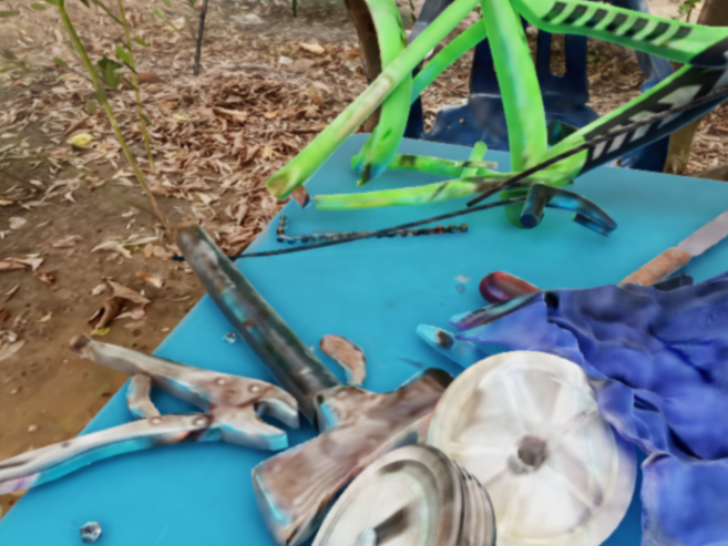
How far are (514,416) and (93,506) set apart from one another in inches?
8.86

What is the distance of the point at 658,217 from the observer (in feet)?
2.018

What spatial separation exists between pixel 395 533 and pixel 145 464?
6.82 inches

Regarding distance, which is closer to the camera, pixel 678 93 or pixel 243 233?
pixel 678 93

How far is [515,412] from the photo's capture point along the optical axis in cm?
32.9

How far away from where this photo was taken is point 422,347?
0.467 m

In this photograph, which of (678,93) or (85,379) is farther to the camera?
(85,379)

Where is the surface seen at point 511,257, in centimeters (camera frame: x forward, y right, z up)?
(56.0, 12.2, 1.3)

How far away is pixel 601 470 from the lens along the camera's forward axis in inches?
12.60

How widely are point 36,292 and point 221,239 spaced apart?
46.1 centimetres

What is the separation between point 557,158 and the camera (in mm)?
523

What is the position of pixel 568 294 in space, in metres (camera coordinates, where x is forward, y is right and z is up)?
(0.412, 0.125, -0.013)

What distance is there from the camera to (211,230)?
6.029 ft

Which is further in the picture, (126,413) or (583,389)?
(126,413)

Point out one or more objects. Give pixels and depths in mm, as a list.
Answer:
- rusty pliers (224, 420): 393 mm
- curved brown scrap (354, 366): 448 mm
- hammer (349, 416): 377 mm
- knife (688, 245): 561 mm

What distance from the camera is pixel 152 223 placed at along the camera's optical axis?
1869 millimetres

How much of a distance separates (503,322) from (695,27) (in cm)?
27.5

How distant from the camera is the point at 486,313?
0.425 meters
